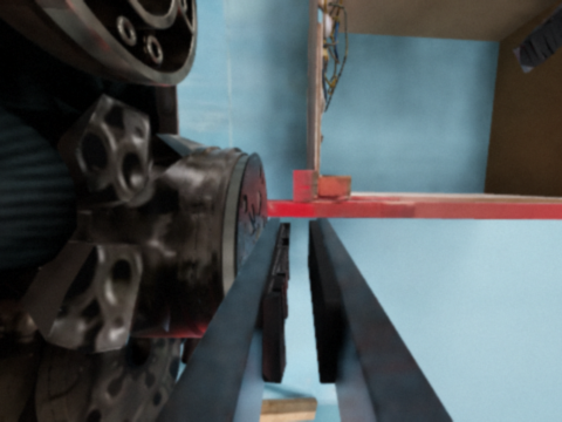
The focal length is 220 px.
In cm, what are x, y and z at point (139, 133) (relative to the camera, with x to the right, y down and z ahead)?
(-6.0, -3.4, 10.8)

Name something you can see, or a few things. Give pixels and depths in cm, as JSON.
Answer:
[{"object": "round metal machine component", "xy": [228, 269], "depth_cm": 10.6}]

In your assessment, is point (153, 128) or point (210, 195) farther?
point (153, 128)

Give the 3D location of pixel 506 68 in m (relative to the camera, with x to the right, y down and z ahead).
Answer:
(0.673, -0.420, 0.574)

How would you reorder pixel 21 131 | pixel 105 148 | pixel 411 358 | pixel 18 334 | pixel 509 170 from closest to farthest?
pixel 411 358 → pixel 21 131 → pixel 105 148 → pixel 18 334 → pixel 509 170

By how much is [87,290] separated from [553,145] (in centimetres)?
83.3

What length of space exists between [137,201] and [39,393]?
0.102m

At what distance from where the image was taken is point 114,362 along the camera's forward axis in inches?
5.69

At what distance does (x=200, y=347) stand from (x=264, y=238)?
0.119ft

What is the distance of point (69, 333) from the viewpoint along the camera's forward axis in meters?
0.088

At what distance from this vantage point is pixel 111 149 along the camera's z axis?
0.325 feet

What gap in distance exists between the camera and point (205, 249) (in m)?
0.103

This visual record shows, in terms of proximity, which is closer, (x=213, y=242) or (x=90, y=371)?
(x=213, y=242)

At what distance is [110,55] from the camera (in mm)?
87

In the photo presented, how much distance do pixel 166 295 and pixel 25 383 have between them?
0.083 meters

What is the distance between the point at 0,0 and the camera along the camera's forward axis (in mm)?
72

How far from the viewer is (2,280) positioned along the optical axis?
0.086 m

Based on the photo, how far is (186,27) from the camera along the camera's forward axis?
13.9 centimetres
